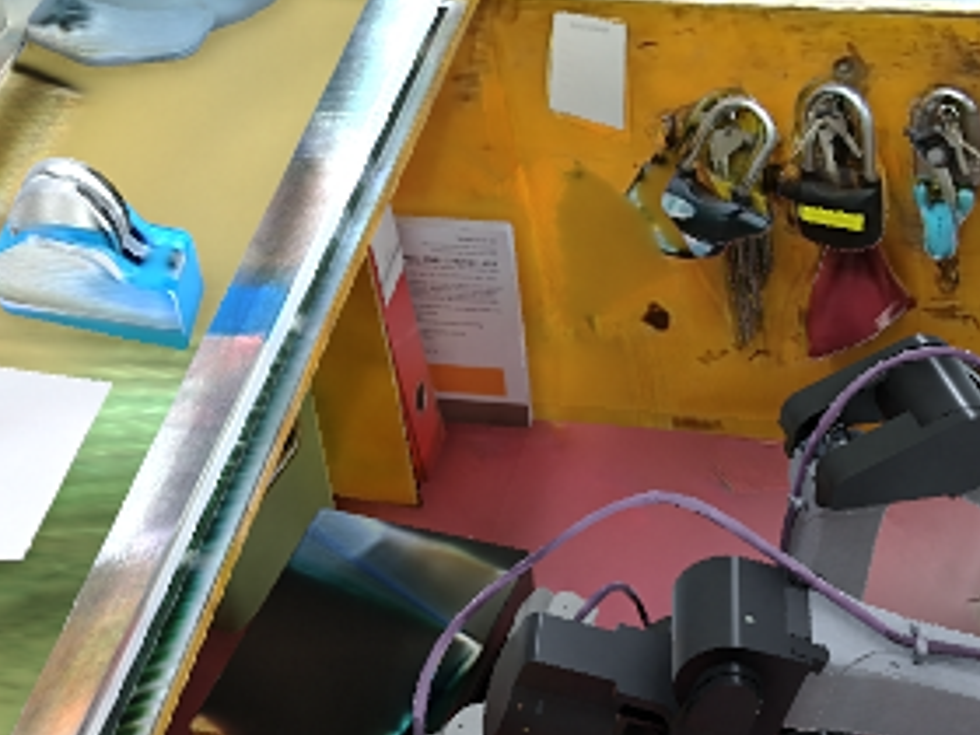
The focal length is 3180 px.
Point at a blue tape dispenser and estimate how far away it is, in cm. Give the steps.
Pixel: (68, 260)
Edge pixels: (3, 228), (198, 270)
Apparent size = √((198 - 3)² + (270 - 228)²) = 199 px
Real size ≈ 12.5 cm
Depth = focal length · real size / apparent size = 3180 · 12.5 / 199 = 199.7 cm
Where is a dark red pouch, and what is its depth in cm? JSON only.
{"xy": [834, 302], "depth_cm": 243.8}
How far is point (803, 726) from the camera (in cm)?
163.3
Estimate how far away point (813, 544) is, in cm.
206.6
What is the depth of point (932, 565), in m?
2.44
